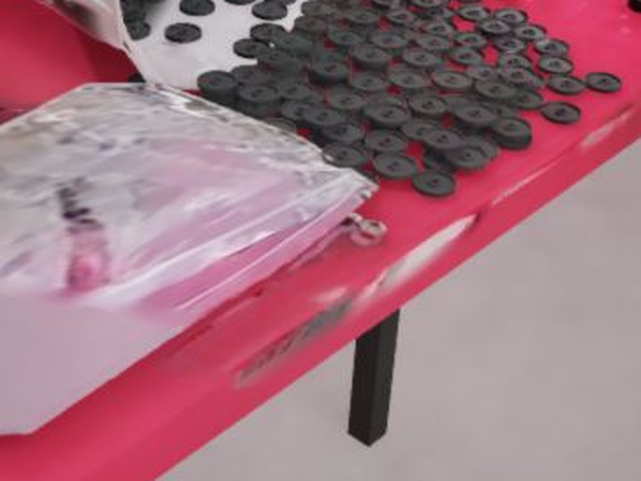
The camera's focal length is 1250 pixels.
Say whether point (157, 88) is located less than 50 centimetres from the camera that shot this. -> No
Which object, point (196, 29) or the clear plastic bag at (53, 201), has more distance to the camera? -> point (196, 29)
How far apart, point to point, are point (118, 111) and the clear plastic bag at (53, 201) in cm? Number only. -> 14.1
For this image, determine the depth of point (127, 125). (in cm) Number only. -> 97.7
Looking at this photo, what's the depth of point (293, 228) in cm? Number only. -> 87.8
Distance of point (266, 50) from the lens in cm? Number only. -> 110.6
